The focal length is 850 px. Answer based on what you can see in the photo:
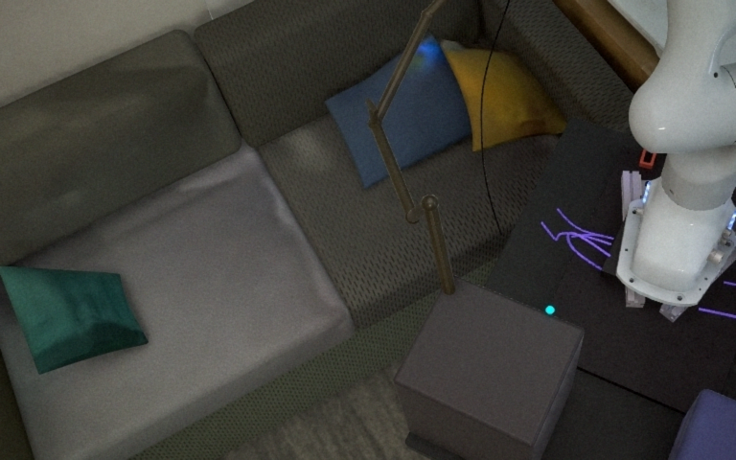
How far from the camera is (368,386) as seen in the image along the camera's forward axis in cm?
224.0

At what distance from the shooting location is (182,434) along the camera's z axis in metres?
1.951

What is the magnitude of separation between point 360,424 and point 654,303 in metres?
0.972

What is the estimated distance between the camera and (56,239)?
1.981 metres

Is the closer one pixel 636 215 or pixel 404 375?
pixel 404 375

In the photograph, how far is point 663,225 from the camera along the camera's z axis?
4.462 feet

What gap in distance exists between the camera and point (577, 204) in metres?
1.582

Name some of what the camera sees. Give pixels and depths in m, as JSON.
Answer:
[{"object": "teal cushion", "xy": [93, 310], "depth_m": 1.823}, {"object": "dark grey box", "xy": [474, 346], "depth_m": 1.206}]

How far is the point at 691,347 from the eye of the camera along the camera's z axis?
4.619 feet

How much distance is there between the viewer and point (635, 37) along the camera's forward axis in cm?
187.8

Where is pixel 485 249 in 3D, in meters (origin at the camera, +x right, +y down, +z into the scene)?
(0.267, 0.045, 1.939)

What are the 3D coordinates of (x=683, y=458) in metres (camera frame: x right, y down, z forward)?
(0.442, 0.320, 1.192)

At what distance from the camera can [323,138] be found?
208.8 cm

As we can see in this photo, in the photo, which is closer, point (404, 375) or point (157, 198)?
point (404, 375)

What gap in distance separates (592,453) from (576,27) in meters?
1.076

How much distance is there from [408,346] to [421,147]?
536 millimetres

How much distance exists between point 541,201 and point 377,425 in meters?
0.866

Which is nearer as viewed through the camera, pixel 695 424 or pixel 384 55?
pixel 695 424
